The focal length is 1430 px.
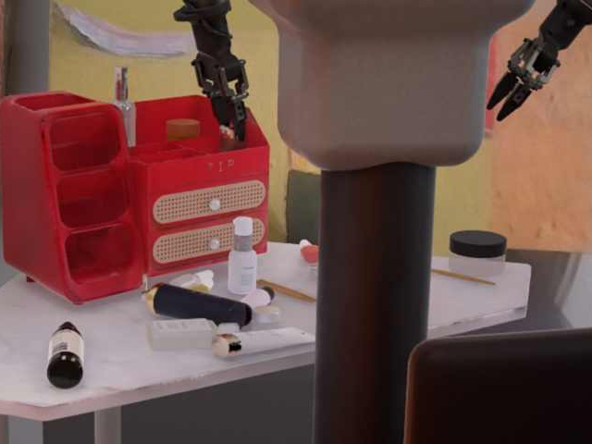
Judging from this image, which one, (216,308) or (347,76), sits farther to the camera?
(216,308)

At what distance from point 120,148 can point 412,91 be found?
21.05 inches

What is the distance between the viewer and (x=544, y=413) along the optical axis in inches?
41.57

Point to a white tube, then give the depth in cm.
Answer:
[291, 337], 175.8 cm

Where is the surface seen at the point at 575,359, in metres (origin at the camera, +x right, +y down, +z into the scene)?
(0.206, 0.101, 1.053)

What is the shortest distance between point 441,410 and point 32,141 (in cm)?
96.5

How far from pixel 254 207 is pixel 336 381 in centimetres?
47.1

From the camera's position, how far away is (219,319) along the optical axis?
1.783 m

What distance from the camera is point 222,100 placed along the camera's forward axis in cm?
203.6

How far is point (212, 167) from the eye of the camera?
6.437ft

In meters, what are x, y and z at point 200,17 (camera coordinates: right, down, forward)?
(-0.130, -0.278, 1.935)

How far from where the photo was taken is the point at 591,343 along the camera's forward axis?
106.2 cm

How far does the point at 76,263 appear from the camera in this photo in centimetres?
200.2

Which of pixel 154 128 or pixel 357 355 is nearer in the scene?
pixel 357 355

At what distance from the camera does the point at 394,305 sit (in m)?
1.582

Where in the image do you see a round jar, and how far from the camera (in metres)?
[498, 267], 2.071 metres

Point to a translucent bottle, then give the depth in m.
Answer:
(182, 333), 1.727 m

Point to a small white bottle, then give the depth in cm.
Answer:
(243,262), 194.4 cm

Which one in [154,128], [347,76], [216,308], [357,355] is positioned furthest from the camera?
[154,128]

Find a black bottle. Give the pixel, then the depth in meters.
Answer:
[72, 346], 1.625 meters

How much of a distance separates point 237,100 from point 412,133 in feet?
1.643

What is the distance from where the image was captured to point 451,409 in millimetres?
1033
